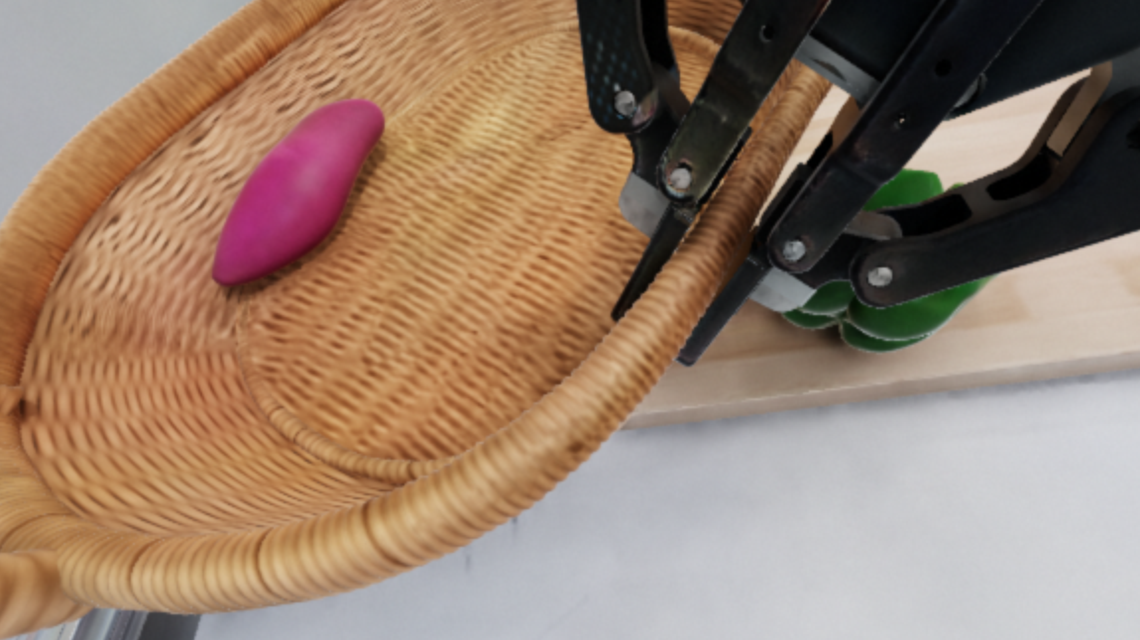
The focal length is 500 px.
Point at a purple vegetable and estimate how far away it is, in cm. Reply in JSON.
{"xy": [320, 153], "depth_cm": 22.8}
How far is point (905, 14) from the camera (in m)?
0.085
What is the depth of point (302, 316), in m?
0.222
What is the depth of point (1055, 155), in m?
0.098
